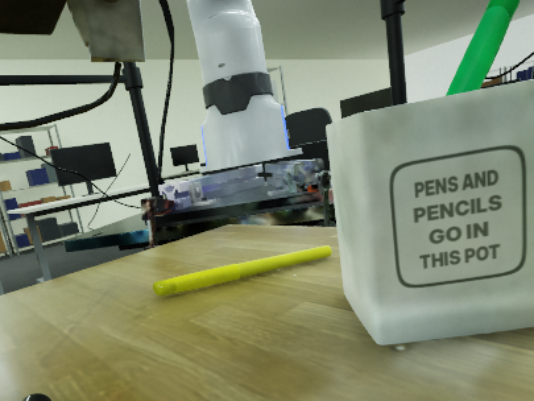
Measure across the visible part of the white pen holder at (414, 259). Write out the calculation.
Physical size ≈ 9.4 cm
Opposite edges: (436, 97), (462, 336)
Size in the image = √((462 - 436)² + (336 - 97)²) = 240 px
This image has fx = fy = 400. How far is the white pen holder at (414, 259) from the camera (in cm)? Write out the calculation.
Distance from the camera = focal length · physical size / size in the image = 400 · 9.4 / 240 = 15.7 cm
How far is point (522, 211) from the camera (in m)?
0.150
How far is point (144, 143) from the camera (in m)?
0.918
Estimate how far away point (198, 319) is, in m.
0.234
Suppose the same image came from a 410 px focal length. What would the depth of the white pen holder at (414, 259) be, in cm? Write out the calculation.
Distance from the camera = focal length · physical size / size in the image = 410 · 9.4 / 240 = 16.1 cm
